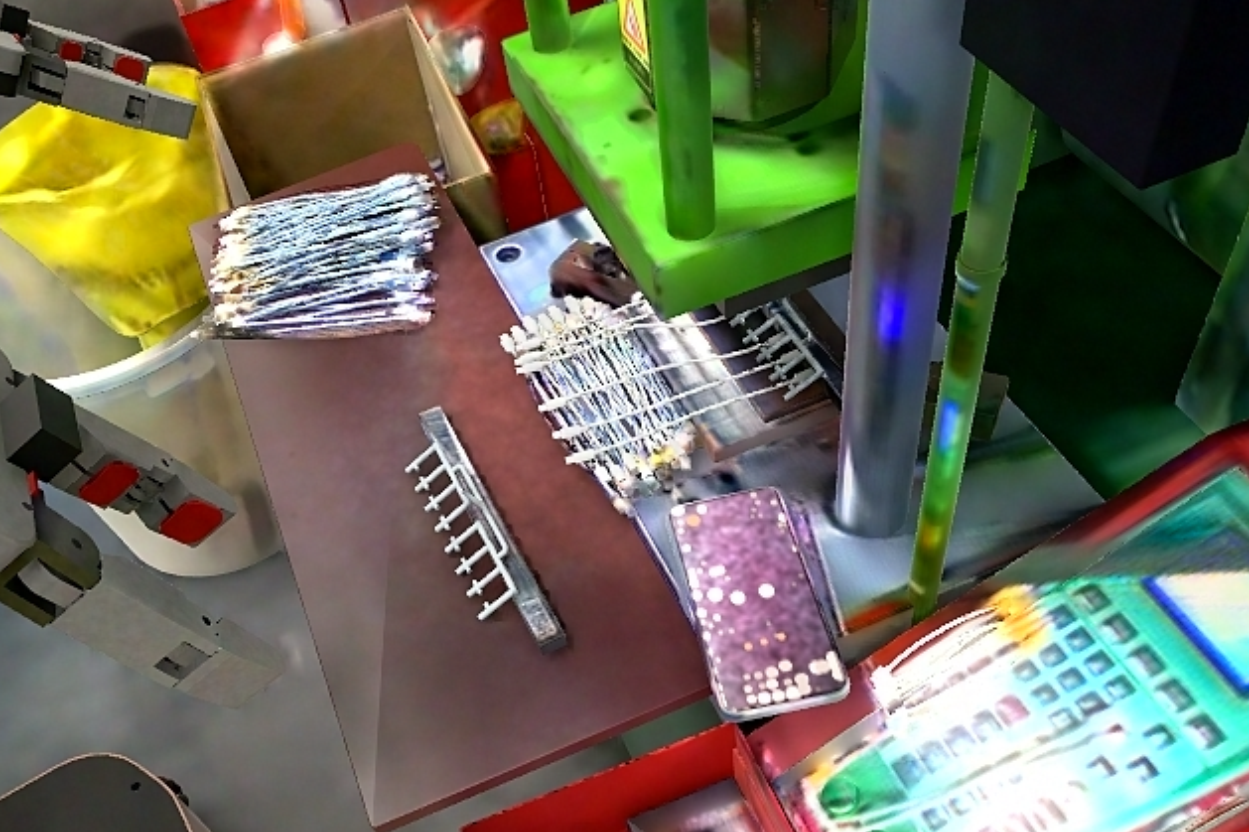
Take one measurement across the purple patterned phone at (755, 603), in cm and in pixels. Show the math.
Real size: about 7.9 cm
Opposite edges: (693, 621), (815, 587)
Apparent size = sqrt((815 - 693)^2 + (621 - 587)^2) = 127 px
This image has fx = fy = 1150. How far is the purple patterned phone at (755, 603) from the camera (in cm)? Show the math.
Depth = focal length * real size / apparent size = 1150 * 7.9 / 127 = 71.5 cm
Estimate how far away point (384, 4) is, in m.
1.483
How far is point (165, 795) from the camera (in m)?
1.362
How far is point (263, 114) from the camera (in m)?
1.437
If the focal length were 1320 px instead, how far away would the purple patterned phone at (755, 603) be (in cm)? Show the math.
Depth = focal length * real size / apparent size = 1320 * 7.9 / 127 = 82.1 cm
